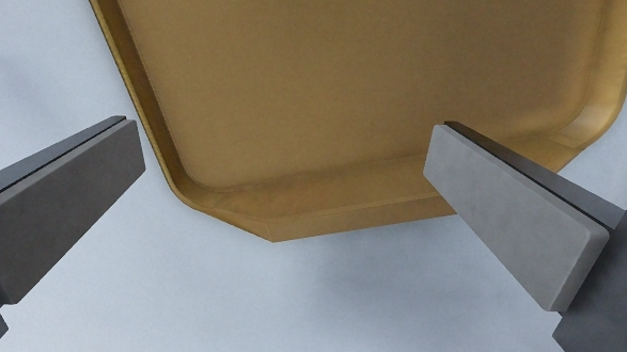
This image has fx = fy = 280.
Does the TCP fall short of the spot at <264, 91> after 5 cm along its heading? True or false?
true
How far is the spot at <252, 229> in front of your fingers, counting only the direction they point? Use a full sentence.
The gripper's remaining advance to be level with the spot at <252, 229> is 8.6 cm.
wrist cam: the spot at <252, 229> above or below the jaws' center line, how far
Use a full sentence.
The gripper's vertical error to the spot at <252, 229>, expressed in its own frame, is 10.5 cm down.
In the left-right direction, how far is the spot at <252, 229> from the fingers? Use a full sentence.
Centering the tool tip on the spot at <252, 229> calls for a sideways translation of 2.5 cm left.
Should the end effector go left or right so it's aligned with the spot at <264, 91>? Use a full sentence.
With the gripper as reference, the spot at <264, 91> sits to the left.
